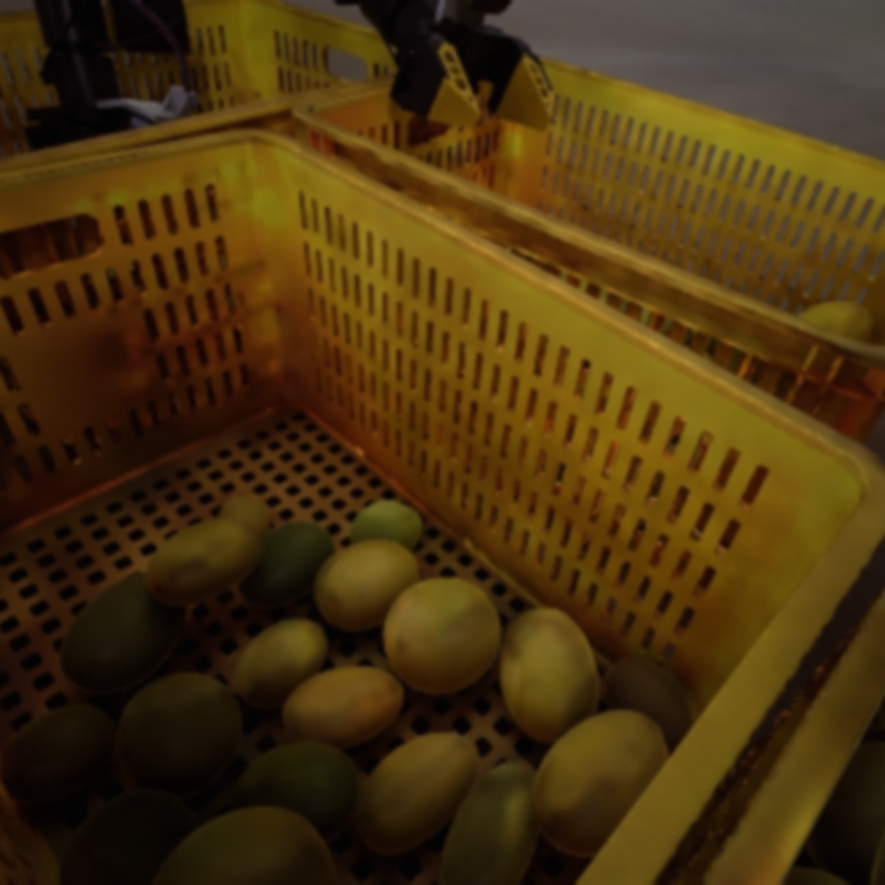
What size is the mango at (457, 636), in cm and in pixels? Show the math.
True span ≈ 7.2 cm
Edges: (384, 636), (499, 636)
Span in pixels = 499 − 384 = 115 px
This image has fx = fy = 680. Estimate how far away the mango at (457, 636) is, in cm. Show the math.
Depth = focal length × true span / span in pixels = 680 × 7.2 / 115 = 42.6 cm
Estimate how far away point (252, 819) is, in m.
0.310
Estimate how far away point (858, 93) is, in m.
1.864
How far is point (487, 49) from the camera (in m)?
0.605
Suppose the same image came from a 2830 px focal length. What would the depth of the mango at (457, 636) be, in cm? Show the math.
Depth = focal length × true span / span in pixels = 2830 × 7.2 / 115 = 177.2 cm
